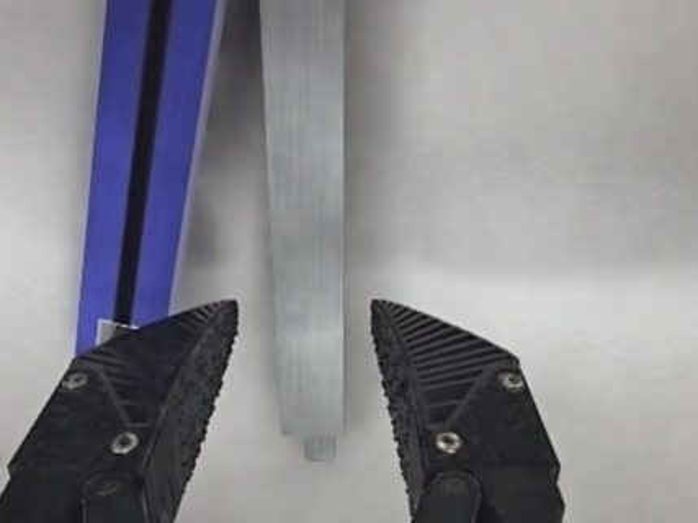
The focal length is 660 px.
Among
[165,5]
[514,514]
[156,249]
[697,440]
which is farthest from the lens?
[697,440]

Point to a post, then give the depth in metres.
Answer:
[296,41], 0.159 metres

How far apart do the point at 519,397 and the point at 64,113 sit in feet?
0.473

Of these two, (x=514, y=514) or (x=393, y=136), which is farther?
(x=393, y=136)

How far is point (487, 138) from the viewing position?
19.0cm

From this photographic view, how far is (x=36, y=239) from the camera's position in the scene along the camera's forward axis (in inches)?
7.96

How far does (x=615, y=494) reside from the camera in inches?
9.71

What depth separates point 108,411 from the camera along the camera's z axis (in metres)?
0.131

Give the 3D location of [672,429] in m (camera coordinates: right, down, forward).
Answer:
(0.114, 0.059, 0.234)

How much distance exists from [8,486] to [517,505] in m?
0.086

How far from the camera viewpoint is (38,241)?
0.664 ft

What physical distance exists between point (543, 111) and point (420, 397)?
0.314ft

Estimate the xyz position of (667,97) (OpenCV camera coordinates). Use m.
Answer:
(0.089, -0.046, 0.186)

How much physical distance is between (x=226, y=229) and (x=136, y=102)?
0.158 ft

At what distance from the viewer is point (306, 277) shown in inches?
7.30

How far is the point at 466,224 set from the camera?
20.1cm

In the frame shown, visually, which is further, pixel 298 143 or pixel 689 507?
pixel 689 507

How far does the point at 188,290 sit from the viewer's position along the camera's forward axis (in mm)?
210
